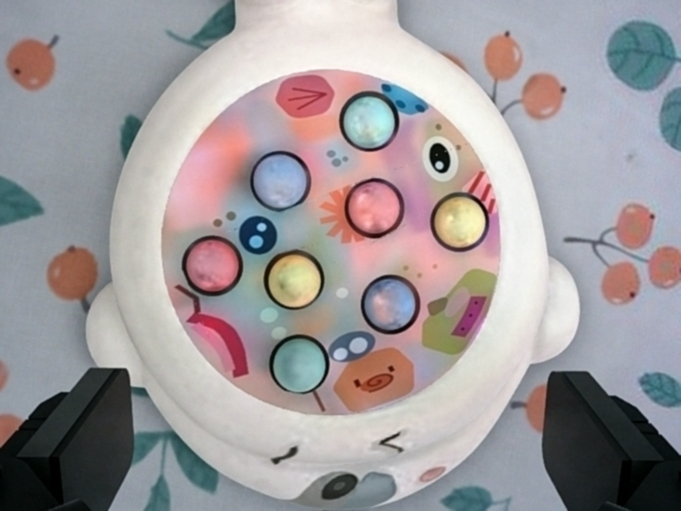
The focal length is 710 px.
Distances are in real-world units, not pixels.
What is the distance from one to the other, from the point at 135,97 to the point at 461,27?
0.164 metres

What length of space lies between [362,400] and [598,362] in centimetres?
13.5

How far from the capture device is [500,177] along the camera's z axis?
0.994 feet

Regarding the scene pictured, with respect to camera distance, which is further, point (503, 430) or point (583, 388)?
point (503, 430)

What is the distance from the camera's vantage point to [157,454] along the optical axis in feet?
1.144

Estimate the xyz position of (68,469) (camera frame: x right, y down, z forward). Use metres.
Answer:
(-0.042, 0.033, 0.110)

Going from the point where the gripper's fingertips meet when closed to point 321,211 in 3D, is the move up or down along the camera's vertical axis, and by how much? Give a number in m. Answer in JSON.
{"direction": "up", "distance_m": 0.049}

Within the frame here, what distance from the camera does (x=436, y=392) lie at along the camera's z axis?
0.999 ft

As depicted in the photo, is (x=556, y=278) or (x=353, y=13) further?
(x=556, y=278)

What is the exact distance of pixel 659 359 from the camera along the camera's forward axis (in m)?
0.361

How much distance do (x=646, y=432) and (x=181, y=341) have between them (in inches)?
8.33

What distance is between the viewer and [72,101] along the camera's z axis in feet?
1.120

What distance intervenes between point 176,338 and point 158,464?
8.8 cm

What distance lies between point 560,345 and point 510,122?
0.368 feet

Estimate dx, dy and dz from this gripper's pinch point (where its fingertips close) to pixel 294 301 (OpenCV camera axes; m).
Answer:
(-0.018, -0.012, 0.139)

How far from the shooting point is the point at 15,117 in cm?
34.0

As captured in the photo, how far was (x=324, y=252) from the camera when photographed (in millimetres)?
300

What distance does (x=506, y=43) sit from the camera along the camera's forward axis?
0.352m

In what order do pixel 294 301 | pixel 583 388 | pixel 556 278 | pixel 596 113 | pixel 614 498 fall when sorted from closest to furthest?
pixel 614 498 → pixel 583 388 → pixel 294 301 → pixel 556 278 → pixel 596 113

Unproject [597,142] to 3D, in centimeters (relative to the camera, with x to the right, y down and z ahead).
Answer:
(12.9, -5.7, 35.5)

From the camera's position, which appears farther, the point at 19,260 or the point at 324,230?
the point at 19,260

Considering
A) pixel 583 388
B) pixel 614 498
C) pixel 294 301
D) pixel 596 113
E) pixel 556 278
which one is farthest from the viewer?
pixel 596 113

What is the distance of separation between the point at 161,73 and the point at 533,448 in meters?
0.263

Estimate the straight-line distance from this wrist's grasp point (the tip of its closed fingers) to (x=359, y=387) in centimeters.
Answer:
15.4

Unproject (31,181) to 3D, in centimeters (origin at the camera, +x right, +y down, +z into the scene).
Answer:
(-15.0, -3.6, 34.1)

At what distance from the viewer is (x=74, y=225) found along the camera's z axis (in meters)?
0.343

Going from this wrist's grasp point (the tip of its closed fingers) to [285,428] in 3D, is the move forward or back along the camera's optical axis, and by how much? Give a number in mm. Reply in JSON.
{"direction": "forward", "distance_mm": 151}
